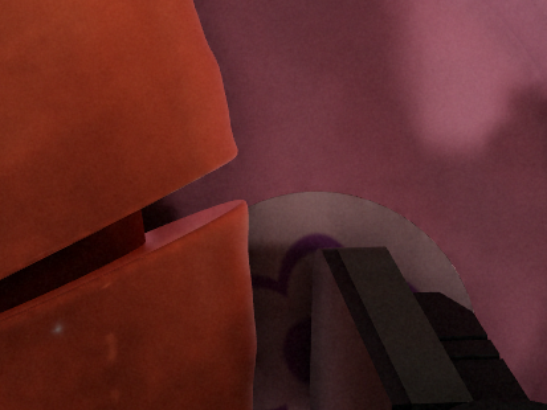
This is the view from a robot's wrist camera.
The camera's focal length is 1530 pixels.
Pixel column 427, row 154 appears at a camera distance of 6.5 inches.
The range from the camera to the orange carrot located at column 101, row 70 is 5.2 inches.
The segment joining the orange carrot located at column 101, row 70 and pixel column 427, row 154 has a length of 1.8 inches.
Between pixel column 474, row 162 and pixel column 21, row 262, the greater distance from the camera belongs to pixel column 474, row 162.
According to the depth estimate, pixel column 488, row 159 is 6.5 inches from the camera.
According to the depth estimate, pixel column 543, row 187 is 6.4 inches from the camera.
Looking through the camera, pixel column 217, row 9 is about 6.6 inches away.
